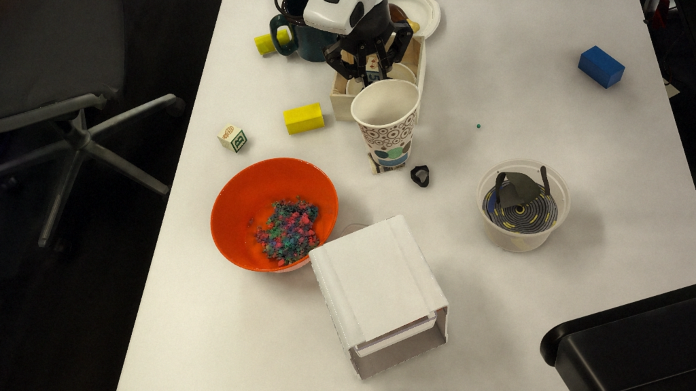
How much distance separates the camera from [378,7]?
0.724 m

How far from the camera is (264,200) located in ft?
2.716

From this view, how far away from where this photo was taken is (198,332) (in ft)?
2.447

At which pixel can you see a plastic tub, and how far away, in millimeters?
(563, 193), 703 millimeters

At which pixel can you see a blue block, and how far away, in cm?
(603, 69), 83.8 cm

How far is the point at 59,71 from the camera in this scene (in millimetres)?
1393

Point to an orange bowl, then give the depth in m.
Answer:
(238, 214), 0.802 m

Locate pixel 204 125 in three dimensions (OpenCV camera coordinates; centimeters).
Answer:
(-24.2, -11.7, 93.8)

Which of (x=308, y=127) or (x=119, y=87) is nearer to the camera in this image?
(x=308, y=127)

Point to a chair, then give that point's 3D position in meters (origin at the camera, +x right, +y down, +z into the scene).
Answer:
[64,42], at (-0.757, -0.409, 1.486)

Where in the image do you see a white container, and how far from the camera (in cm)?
(392, 278), 59.6 cm

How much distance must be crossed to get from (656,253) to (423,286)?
33.8cm

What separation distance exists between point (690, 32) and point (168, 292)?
3.005ft

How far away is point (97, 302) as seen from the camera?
1.675 meters

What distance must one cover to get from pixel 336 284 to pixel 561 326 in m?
0.357

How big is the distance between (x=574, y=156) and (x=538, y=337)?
278 millimetres

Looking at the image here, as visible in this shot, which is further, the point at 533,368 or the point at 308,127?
the point at 308,127

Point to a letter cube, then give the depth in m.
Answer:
(225, 136), 0.877 m

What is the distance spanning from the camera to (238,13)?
1077 millimetres

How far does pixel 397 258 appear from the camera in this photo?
0.607 meters

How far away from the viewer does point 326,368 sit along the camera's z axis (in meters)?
0.695

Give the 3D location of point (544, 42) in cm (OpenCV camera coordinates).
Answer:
(32.6, -25.4, 92.4)

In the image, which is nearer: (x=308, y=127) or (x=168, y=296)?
(x=168, y=296)
